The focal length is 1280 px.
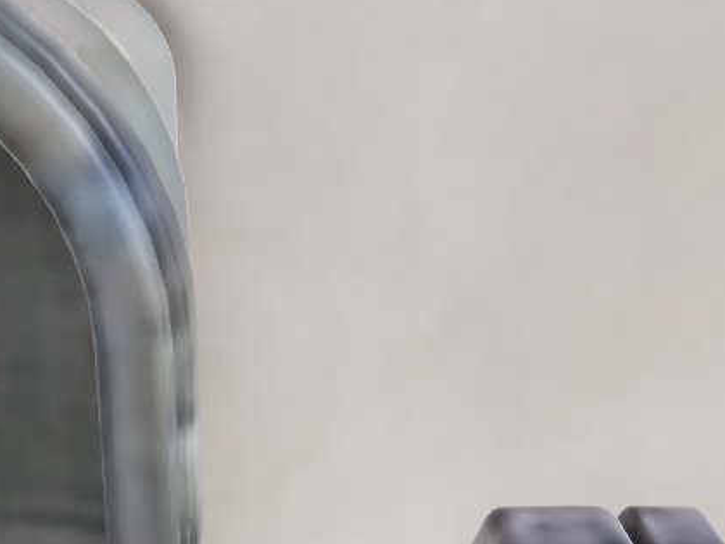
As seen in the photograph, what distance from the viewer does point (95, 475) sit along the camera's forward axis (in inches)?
5.94

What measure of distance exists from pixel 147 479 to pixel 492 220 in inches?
2.63

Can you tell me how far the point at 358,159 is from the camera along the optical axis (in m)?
0.14

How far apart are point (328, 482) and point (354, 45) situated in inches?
2.03

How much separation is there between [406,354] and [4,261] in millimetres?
46

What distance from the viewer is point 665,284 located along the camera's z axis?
13.7cm

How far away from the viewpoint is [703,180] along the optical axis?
0.435ft

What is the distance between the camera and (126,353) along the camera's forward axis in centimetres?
7.4

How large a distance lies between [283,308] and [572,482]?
0.126 feet

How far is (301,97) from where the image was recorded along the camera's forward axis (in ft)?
0.44

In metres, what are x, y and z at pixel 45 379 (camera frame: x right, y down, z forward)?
(-0.037, 0.012, 0.146)

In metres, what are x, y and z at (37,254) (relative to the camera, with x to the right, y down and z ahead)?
(-0.036, -0.002, 0.140)

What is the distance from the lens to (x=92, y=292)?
0.07 m

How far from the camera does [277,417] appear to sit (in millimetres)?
148

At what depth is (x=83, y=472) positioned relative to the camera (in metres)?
0.15

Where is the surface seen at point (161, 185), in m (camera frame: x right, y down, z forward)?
(-0.012, -0.005, 0.074)

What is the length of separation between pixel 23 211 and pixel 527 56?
0.183ft
